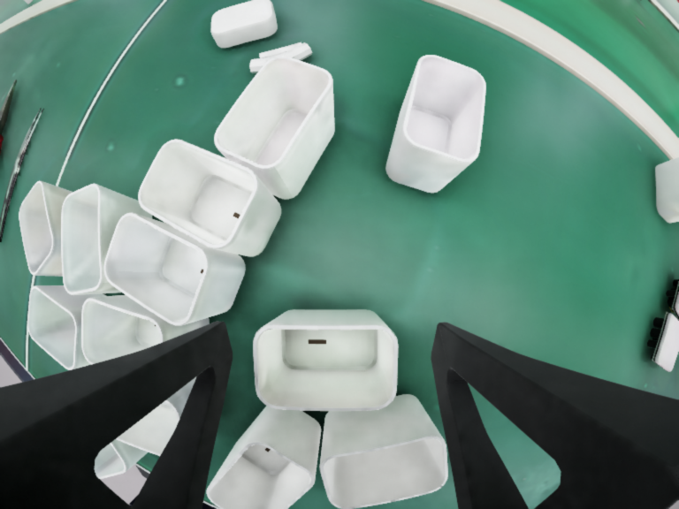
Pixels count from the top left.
Q: Looking at this photo, is pixel 14,196 or the white plastic charger shell at 366,468 farther from where the picture was taken?
A. the white plastic charger shell at 366,468
B. pixel 14,196
A: B. pixel 14,196
Q: Does pixel 22,334 lie farther from the camera than pixel 305,144?
A. Yes
B. No
A: A. Yes
Q: What is the distance between the camera and pixel 234,117?
A. 97 mm
B. 187 mm
C. 26 mm
D. 50 mm
A: A. 97 mm
Q: What is the distance between the camera and pixel 550,215?
A. 567 mm
B. 351 mm
C. 217 mm
D. 134 mm
A: D. 134 mm
Q: In the actual world, pixel 14,196 is how far from the white plastic charger shell at 366,468?
A. 62 mm
B. 185 mm
C. 107 mm
D. 319 mm
A: D. 319 mm
Q: how far between pixel 514,79 and pixel 22,334
A. 393 mm
B. 168 mm
C. 257 mm
D. 602 mm
A: A. 393 mm
